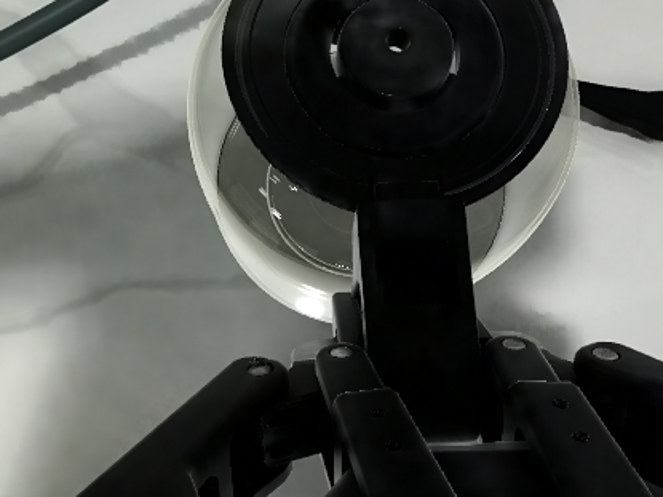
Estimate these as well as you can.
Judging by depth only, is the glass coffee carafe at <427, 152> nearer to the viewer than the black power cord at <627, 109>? Yes
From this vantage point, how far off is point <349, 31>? 15.1 cm
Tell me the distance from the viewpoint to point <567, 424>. 9.0 cm
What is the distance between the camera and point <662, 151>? 25.7 cm
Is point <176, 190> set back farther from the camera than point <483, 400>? Yes
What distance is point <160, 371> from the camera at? 21.9 cm
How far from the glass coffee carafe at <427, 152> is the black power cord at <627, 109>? 13.6 cm
